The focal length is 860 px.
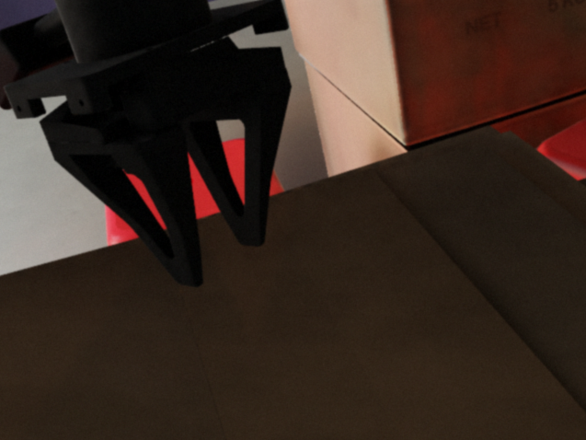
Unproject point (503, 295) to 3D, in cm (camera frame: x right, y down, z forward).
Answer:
(10.7, 3.9, 43.9)

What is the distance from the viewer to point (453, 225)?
1.659 ft

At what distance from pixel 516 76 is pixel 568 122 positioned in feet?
0.513

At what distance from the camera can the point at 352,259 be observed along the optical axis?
0.488m

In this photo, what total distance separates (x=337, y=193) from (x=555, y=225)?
140mm

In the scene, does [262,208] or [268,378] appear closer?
[262,208]

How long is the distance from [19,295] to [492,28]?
952 mm

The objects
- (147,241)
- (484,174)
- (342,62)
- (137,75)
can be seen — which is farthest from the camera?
(342,62)

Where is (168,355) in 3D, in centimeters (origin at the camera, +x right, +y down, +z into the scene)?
(-6.4, 6.9, 44.3)

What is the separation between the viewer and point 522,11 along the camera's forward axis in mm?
1284

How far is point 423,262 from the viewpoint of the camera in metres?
0.472

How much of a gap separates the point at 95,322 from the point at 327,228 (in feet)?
0.479

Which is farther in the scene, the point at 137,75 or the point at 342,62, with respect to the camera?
the point at 342,62

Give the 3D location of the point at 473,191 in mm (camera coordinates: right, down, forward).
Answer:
(112, -17, 535)

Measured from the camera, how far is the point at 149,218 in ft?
1.191

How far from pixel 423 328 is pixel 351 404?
6.0 cm

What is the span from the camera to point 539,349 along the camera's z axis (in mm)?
399

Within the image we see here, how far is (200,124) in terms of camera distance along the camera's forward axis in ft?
1.284

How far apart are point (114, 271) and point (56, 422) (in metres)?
0.129

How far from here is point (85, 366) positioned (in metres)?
0.447

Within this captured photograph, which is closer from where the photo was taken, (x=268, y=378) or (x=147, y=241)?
(x=147, y=241)

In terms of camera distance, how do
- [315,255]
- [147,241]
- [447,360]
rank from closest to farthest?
[147,241] < [447,360] < [315,255]

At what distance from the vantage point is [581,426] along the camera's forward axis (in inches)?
13.80
